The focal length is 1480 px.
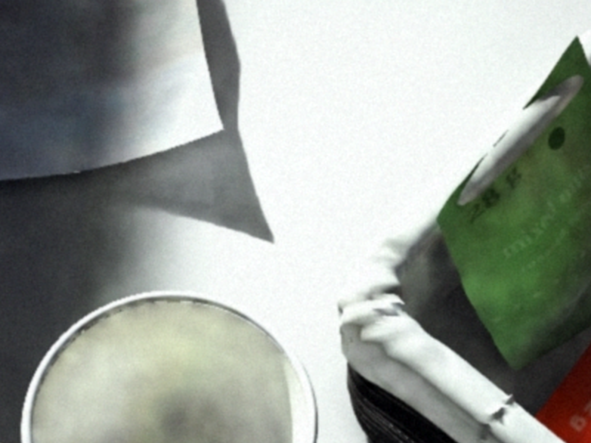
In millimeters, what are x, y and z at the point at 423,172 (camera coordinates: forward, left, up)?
(648, -56, 22)

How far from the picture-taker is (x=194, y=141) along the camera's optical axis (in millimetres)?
644

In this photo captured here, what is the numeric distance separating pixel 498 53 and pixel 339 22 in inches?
2.99

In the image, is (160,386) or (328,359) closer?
(160,386)

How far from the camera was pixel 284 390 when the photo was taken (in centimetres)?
46.9

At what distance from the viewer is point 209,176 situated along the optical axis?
2.080ft

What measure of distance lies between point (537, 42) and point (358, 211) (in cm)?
13.5

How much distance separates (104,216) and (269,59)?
0.113m

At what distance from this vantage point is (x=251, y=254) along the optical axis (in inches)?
24.20

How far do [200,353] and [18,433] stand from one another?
108 mm

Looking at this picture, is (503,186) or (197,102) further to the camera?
(197,102)

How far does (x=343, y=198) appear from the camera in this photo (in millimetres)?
635

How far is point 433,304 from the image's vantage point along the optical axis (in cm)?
59.0

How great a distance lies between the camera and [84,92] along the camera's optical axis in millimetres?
645

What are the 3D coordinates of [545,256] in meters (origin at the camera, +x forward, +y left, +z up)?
(0.562, -0.095, -0.013)

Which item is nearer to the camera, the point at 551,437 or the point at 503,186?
the point at 551,437

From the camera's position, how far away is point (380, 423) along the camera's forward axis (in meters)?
0.551
